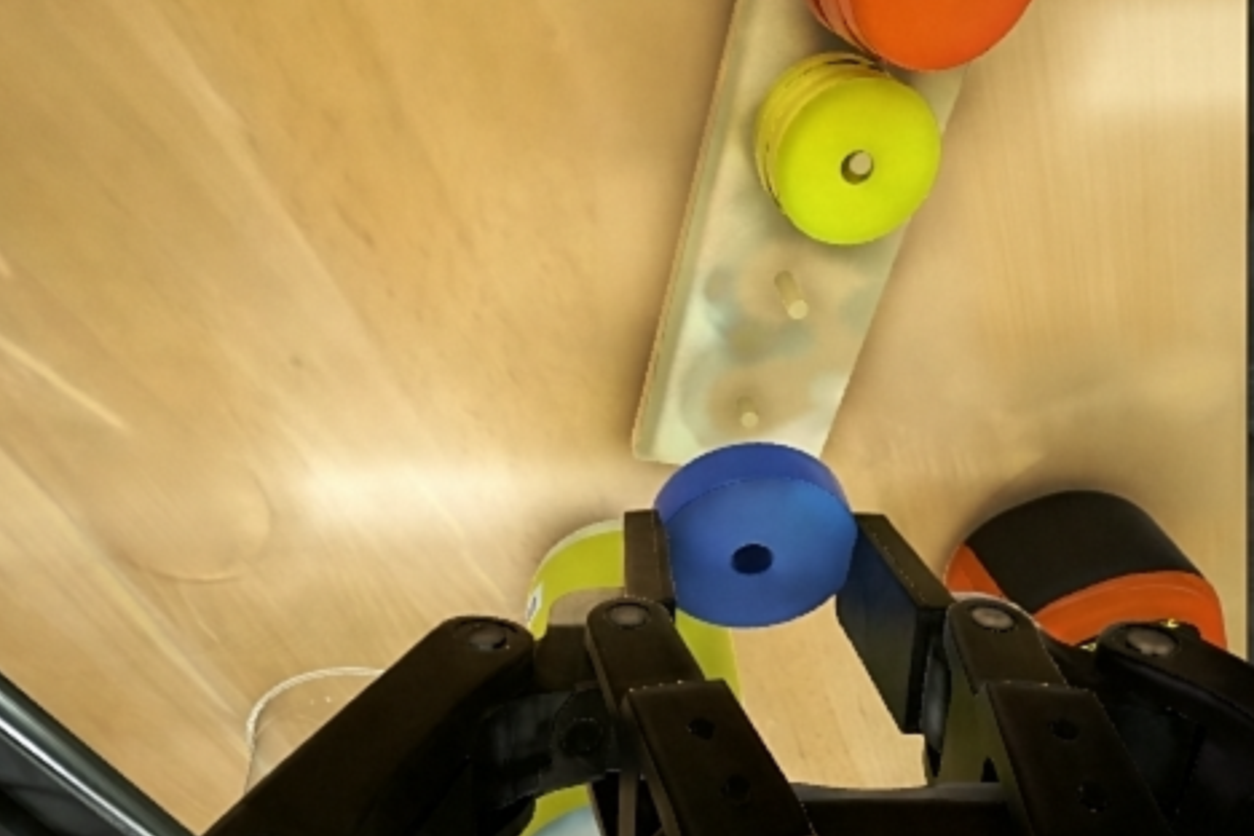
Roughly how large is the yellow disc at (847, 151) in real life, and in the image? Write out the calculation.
Physical span: about 3.8 cm
Edge pixels: (793, 96), (910, 214)
Apparent span = sqrt((910 - 793)^2 + (214 - 96)^2) = 166 px
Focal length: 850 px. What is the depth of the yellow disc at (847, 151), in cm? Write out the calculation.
Depth = focal length * physical span / apparent span = 850 * 3.8 / 166 = 19.5 cm
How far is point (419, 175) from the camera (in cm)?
23.0
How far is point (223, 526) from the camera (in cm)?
29.1
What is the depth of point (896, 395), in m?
0.274
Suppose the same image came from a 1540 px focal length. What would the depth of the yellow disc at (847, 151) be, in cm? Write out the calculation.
Depth = focal length * physical span / apparent span = 1540 * 3.8 / 166 = 35.3 cm
